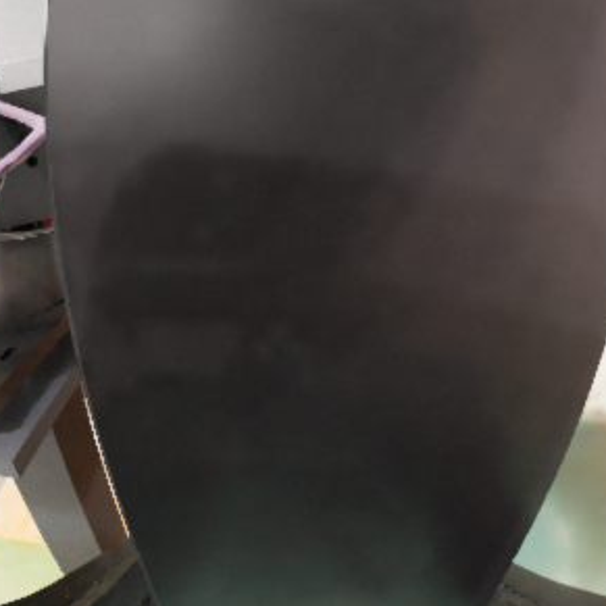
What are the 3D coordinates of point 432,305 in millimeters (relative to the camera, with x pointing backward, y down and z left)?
(-31, 0, -9)

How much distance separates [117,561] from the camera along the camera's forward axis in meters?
0.065

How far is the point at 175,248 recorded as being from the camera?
27 mm

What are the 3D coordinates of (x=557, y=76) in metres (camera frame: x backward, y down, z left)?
(-0.025, -0.016, -0.018)

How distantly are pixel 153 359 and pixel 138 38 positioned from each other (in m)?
0.021

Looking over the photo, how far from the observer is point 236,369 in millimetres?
31

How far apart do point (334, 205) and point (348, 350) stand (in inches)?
0.41

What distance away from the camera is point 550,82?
2.5 centimetres

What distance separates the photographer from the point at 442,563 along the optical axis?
45mm

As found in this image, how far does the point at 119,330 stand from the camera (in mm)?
29

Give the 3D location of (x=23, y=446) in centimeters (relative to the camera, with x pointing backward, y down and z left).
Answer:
(-19.0, 7.2, 14.0)

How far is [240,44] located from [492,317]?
26 millimetres

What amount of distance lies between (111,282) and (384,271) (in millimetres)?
18

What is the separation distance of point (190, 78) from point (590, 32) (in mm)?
28

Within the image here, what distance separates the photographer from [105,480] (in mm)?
347

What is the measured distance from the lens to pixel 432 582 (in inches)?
1.82

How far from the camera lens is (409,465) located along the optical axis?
1.45 inches
